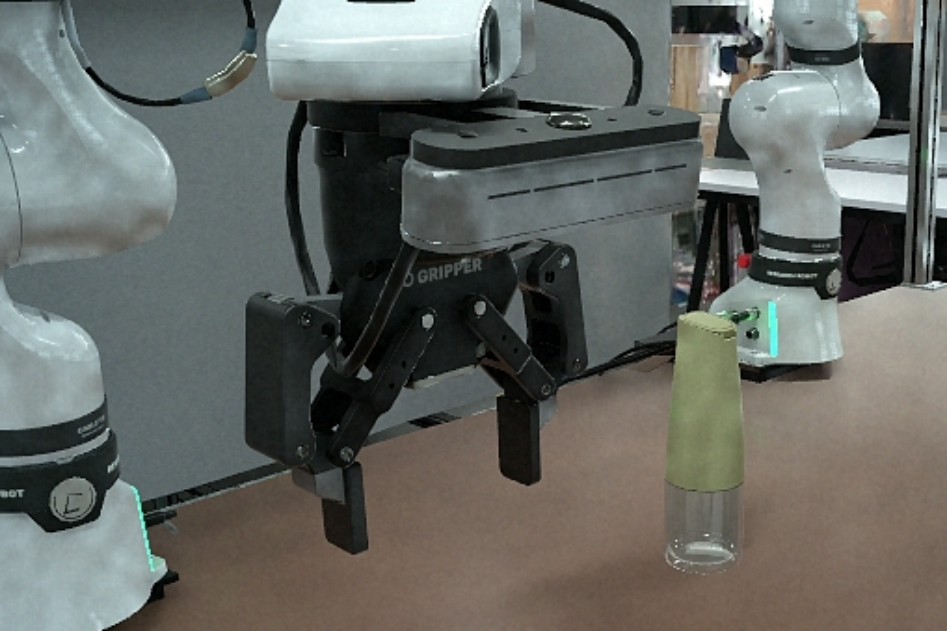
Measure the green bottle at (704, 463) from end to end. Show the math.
Actual size: about 23.5 cm
Opposite edges: (704, 311), (704, 572)
Size in the image = 572 - 311 = 261 px
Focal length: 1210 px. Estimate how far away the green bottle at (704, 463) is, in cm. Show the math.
Distance = focal length * actual size / size in the image = 1210 * 23.5 / 261 = 108.9 cm
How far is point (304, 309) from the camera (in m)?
0.417
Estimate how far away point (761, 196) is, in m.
1.644
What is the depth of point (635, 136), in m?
0.399
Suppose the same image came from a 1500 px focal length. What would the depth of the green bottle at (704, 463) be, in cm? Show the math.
Distance = focal length * actual size / size in the image = 1500 * 23.5 / 261 = 135.1 cm
